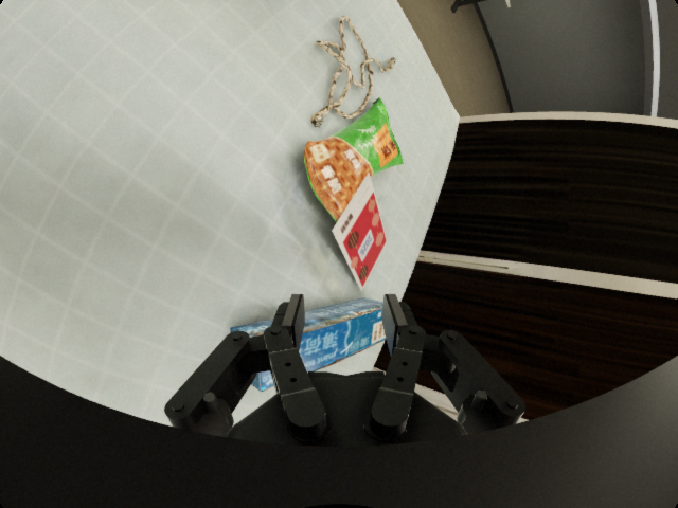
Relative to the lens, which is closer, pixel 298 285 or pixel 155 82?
pixel 155 82

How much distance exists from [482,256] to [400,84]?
24.09 inches

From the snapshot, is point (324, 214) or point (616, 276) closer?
point (324, 214)

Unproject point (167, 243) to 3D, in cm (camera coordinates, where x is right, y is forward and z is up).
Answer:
(-14.2, 21.3, 0.8)

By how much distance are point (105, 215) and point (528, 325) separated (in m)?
0.755

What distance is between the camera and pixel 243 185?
0.261 metres

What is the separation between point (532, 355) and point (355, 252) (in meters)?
0.470

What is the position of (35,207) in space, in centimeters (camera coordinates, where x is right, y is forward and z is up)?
(-22.1, 12.6, 3.4)

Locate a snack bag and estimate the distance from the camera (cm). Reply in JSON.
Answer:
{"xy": [366, 150], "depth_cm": 32.2}

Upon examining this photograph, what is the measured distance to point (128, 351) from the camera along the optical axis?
190 mm

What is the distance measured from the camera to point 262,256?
0.285 meters

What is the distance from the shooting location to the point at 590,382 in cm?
38.6

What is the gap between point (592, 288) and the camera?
0.549 metres

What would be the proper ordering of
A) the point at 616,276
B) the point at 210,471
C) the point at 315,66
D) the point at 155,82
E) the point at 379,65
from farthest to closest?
the point at 616,276 > the point at 379,65 > the point at 315,66 > the point at 155,82 > the point at 210,471

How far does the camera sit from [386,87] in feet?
1.338

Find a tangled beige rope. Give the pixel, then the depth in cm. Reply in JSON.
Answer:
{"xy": [335, 106], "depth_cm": 32.1}

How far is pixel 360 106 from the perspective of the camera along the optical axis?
14.40 inches

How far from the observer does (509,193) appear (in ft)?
2.512

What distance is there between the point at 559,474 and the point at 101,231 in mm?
254
